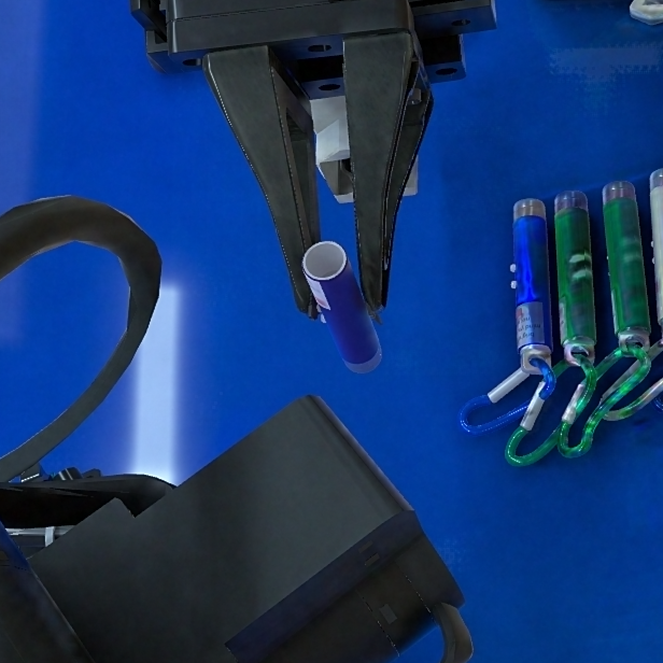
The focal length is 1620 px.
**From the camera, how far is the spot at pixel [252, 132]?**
17.9 inches

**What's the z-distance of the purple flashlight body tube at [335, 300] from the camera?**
17.9 inches

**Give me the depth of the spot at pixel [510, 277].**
24.2 inches

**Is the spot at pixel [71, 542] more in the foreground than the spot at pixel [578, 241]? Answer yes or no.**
yes

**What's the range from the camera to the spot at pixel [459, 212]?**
24.9 inches

